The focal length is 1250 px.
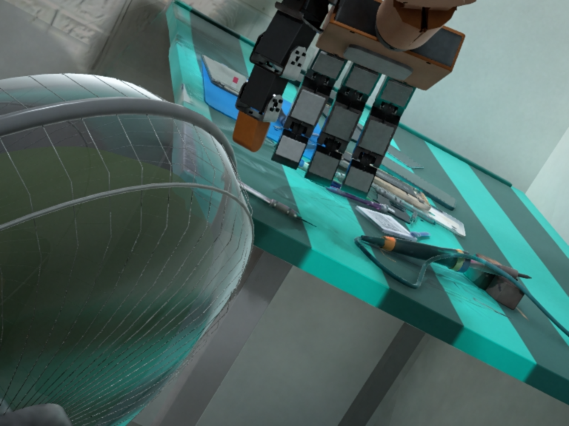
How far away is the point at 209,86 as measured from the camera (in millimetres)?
1653

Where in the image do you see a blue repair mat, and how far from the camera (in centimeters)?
(217,100), 159.9 centimeters

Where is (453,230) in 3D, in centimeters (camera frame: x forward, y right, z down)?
(165.0, 22.2, 2.3)

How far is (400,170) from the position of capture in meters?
1.816

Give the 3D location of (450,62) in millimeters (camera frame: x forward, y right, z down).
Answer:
(1100, 146, -132)

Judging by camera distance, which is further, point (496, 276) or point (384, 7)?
point (496, 276)

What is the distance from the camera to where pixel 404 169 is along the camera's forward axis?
1.840 metres

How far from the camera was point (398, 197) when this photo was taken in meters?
1.667

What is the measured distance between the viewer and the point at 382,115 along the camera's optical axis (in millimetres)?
1293

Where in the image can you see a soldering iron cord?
(494, 268)

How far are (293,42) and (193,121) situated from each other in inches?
14.85

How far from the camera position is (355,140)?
6.067 ft

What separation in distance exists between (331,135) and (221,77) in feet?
1.460

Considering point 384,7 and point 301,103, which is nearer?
point 384,7

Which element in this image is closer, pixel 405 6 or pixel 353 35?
pixel 405 6

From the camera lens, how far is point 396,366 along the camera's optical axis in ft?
7.698

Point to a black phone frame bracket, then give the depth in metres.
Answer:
(398, 208), 1.605 metres

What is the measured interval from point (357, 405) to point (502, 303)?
968 millimetres

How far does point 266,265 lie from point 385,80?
0.731 feet

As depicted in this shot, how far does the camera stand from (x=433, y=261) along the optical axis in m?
1.375

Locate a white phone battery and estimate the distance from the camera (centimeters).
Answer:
(396,228), 148.1 centimeters
